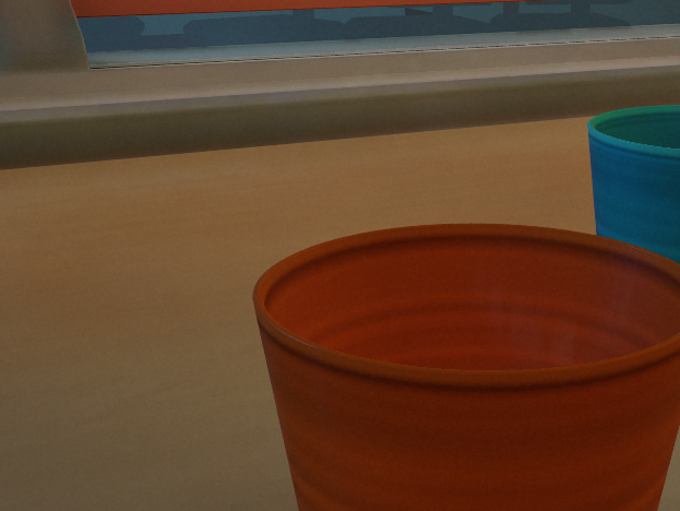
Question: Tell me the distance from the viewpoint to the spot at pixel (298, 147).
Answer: approximately 70.9 cm

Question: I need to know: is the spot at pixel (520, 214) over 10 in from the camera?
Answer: yep

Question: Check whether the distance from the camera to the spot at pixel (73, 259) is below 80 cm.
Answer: yep

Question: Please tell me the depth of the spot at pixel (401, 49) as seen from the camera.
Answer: approximately 78.8 cm

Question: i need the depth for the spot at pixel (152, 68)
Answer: approximately 71.5 cm

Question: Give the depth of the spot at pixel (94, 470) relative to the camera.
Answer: approximately 29.7 cm

